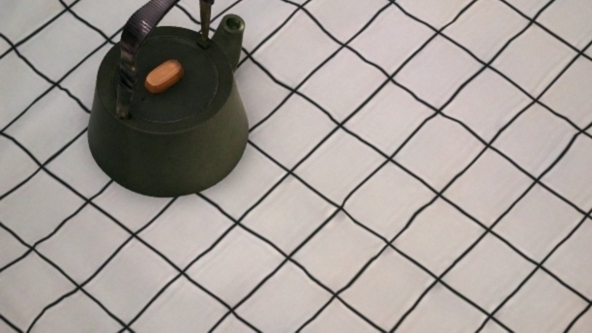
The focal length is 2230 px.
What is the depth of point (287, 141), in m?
1.35
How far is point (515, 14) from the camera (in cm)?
141.3
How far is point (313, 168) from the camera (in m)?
1.34
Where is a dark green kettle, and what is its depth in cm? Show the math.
Position in the image: (150, 153)
Endpoints: (95, 81), (234, 76)
Span in pixels = sqrt((234 - 95)**2 + (81 - 76)**2) = 139 px
Real span ~ 8.1 cm
Distance = focal length * real span / span in pixels = 2230 * 8.1 / 139 = 129.9 cm
